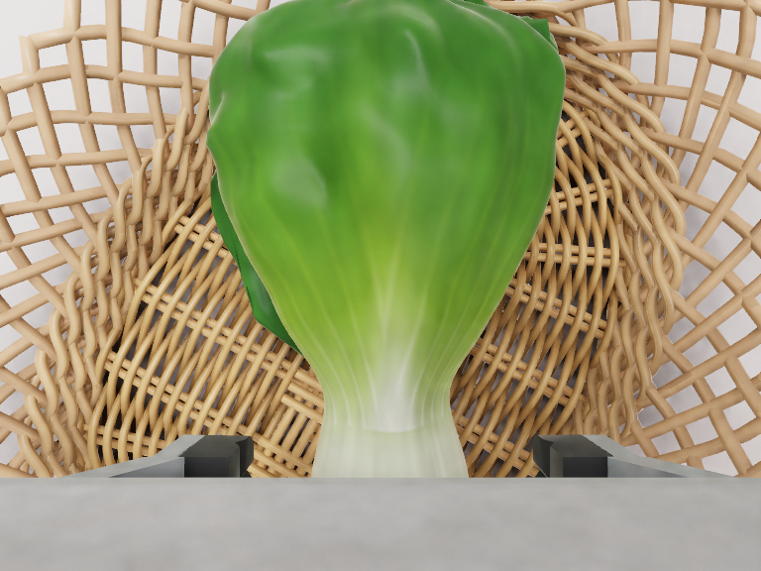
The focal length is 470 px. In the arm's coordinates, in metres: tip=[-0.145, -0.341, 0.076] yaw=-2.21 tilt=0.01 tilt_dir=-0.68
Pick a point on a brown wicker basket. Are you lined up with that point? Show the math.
Brown wicker basket: pixel (77, 370)
Where the gripper would land: (391, 444)
Error right in the picture ≈ -0.109 m
Error up in the picture ≈ 0.012 m
Picture right, in the arm's axes = (cos(yaw), sin(yaw)) = (cos(-2.21), sin(-2.21)) = (-0.597, -0.803)
Picture up, in the arm's axes = (-sin(yaw), cos(yaw)) = (0.803, -0.597)
Move = error right · picture right + error up · picture up = -0.109 · (-0.597, -0.803) + 0.012 · (0.803, -0.597) = (0.075, 0.080) m
Goal = tip + move = (-0.145, -0.341) + (0.075, 0.080) = (-0.070, -0.261) m
Distance to move = √(0.075² + 0.080²) = 0.110 m
Lined up (within 0.02 m)? 0.110 ≥ 0.02, so no
